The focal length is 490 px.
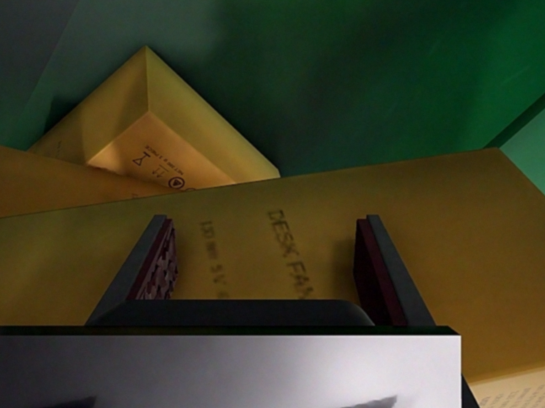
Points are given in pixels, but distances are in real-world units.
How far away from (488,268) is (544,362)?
0.031 meters

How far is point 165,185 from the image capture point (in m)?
0.348

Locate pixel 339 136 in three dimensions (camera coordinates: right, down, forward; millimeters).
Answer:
(64, -64, 463)

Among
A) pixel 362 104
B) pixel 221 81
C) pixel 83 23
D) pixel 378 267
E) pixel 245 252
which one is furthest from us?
pixel 362 104

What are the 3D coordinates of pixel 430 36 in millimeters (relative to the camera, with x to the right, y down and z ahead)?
(133, -141, 408)

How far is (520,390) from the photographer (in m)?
0.136

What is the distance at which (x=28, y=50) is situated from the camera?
0.350m

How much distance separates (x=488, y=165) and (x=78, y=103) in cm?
31.6

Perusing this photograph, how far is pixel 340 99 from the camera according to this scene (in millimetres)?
434

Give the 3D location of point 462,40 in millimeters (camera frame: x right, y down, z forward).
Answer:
(163, -141, 417)

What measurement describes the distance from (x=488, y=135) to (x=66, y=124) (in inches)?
15.84

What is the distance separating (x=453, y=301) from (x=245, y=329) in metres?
0.128

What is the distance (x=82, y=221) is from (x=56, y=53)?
0.240m

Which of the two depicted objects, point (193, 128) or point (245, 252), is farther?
point (193, 128)

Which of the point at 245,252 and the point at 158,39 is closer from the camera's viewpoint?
the point at 245,252

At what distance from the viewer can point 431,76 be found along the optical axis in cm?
43.7

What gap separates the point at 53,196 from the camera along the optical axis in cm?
28.6

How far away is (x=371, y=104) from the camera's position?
0.445 metres

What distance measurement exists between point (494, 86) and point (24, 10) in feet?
1.313

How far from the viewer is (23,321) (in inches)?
5.47

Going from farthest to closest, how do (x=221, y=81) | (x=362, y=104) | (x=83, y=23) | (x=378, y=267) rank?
(x=362, y=104), (x=221, y=81), (x=83, y=23), (x=378, y=267)

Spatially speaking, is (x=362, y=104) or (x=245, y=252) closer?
(x=245, y=252)

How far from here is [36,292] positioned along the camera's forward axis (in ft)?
0.479
